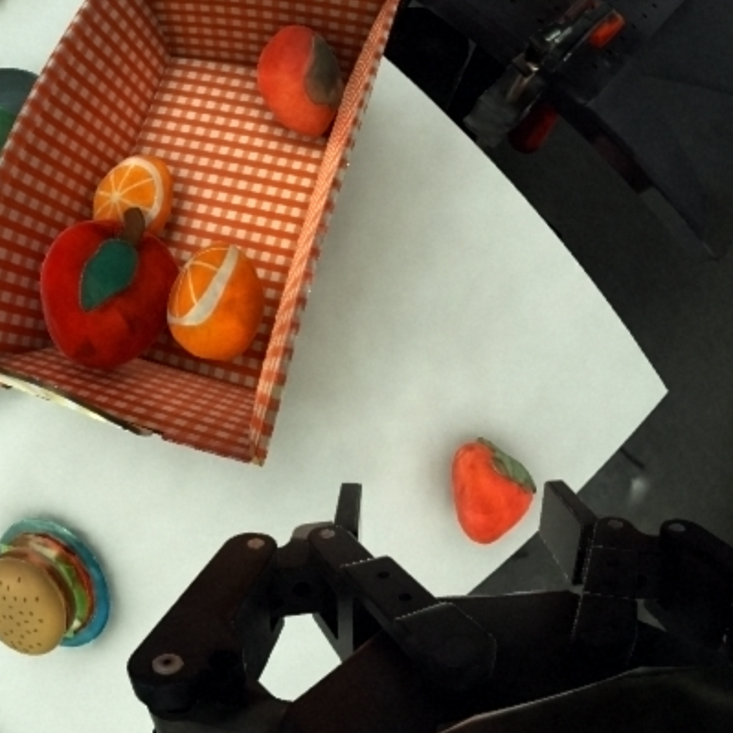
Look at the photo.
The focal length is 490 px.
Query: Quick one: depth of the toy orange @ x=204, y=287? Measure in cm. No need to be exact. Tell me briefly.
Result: 23 centimetres.
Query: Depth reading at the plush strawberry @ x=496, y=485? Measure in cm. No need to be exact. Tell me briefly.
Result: About 25 centimetres from the camera.
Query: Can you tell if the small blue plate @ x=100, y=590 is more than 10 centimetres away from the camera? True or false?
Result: true
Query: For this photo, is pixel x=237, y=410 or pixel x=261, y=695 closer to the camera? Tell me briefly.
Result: Going with pixel x=261, y=695.
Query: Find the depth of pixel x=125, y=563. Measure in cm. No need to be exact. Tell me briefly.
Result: Approximately 28 centimetres.
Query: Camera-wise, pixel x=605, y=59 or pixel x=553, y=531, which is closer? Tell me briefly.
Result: That would be pixel x=553, y=531.
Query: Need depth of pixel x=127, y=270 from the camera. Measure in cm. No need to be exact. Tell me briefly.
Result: The camera is 22 centimetres from pixel x=127, y=270.
